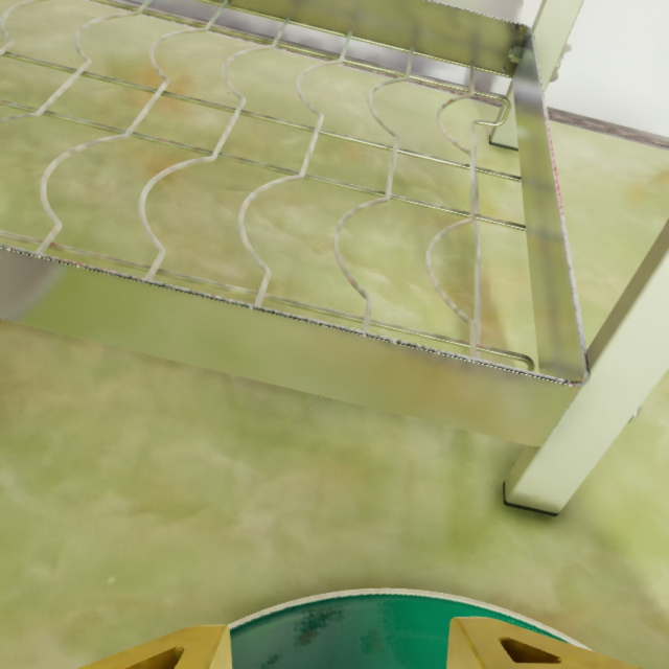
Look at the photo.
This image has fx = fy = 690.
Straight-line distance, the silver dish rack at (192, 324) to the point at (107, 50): 12.1 in.
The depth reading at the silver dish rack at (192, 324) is 7.9 in.
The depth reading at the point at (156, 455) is 9.4 in.
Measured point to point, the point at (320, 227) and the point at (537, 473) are 6.6 in apart.
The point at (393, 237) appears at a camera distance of 13.8 in.
